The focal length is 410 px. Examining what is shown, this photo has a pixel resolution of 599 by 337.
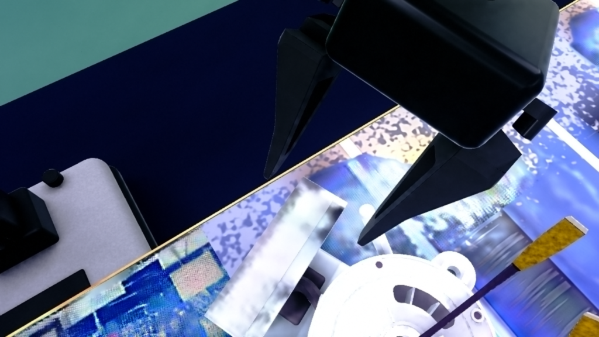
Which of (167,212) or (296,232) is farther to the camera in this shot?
(167,212)

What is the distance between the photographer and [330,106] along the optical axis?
135.3cm

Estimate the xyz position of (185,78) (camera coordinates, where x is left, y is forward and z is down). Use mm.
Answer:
(396, 1404, -311)

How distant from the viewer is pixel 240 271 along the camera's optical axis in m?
0.233

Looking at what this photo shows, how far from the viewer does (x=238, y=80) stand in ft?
4.599

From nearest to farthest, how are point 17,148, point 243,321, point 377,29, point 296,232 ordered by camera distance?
point 377,29
point 243,321
point 296,232
point 17,148

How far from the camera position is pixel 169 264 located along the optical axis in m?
0.373

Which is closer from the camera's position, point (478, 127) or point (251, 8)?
point (478, 127)

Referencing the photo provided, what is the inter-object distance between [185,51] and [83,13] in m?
0.457

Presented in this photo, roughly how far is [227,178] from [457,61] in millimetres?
1181

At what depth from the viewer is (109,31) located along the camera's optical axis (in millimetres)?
1509

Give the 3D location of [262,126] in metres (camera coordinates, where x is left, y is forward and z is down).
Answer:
(0.121, 1.316, -0.136)

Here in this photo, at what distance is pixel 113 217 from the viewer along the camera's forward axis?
3.198 feet

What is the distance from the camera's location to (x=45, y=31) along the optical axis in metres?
1.507

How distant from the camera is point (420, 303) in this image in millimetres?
289

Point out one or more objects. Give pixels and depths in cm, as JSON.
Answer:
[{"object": "yellow tipped cable", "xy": [564, 233], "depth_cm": 20.6}]

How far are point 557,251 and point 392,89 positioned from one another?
0.591ft

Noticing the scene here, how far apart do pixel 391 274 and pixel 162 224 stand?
1003 mm
